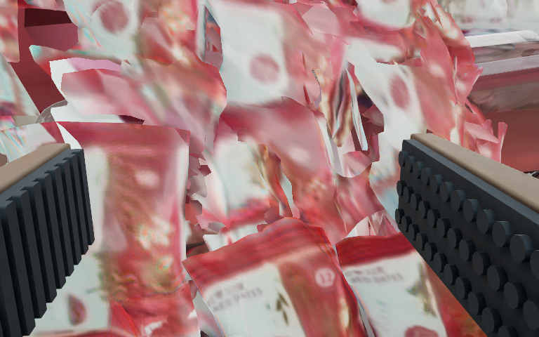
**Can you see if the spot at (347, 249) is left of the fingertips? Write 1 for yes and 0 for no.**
0

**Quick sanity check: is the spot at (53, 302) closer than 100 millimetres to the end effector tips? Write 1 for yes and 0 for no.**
1

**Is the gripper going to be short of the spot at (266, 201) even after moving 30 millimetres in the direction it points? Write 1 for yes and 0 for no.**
1

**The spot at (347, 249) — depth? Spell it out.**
One hundred forty-one millimetres.

